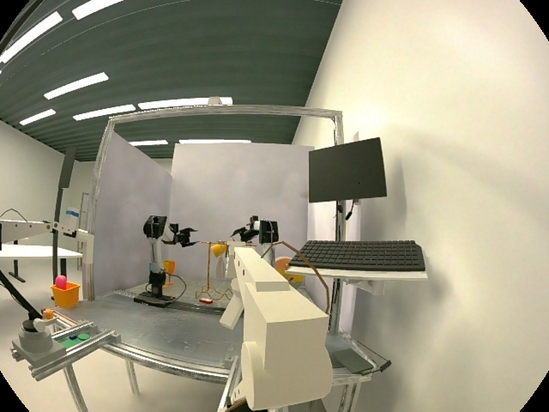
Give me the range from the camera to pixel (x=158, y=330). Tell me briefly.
In camera coordinates, pixel (x=158, y=330) has a depth of 0.66 metres.

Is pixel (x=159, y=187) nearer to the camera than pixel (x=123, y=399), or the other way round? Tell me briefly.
Checking pixel (x=123, y=399) against pixel (x=159, y=187), the one with less depth is pixel (x=123, y=399).

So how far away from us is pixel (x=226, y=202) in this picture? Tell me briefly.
In this image, the depth of pixel (x=226, y=202) is roughly 1.84 metres.

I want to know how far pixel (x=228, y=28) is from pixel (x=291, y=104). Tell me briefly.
From pixel (x=228, y=28) to pixel (x=291, y=104) it is 1.33 metres.

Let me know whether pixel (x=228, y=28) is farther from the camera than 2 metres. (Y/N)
N

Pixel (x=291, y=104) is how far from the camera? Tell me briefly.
Pixel (x=291, y=104) appears at a camera distance of 2.52 metres.

